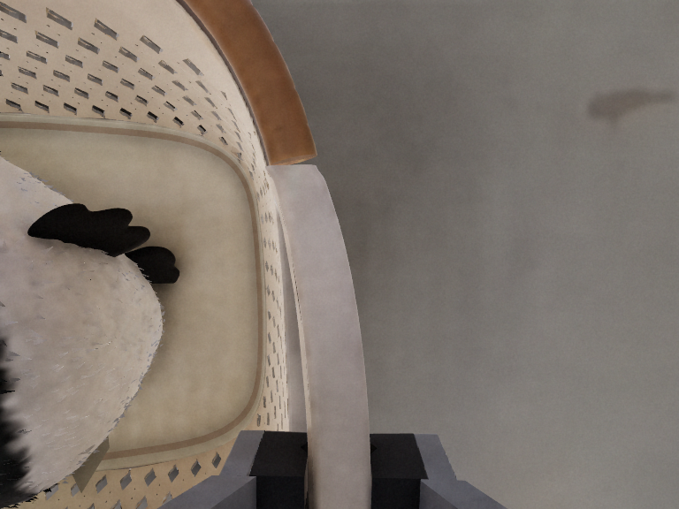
Pixel 395,239 or pixel 49,3: which one is nearer the camera? pixel 49,3
Estimate the distance from the camera to pixel 566,365. approximately 23.9 cm
Pixel 295,78 closer than 30 cm to the lens? Yes or no? yes
From this vantage point, how far off is pixel 622,465? approximately 24.6 cm
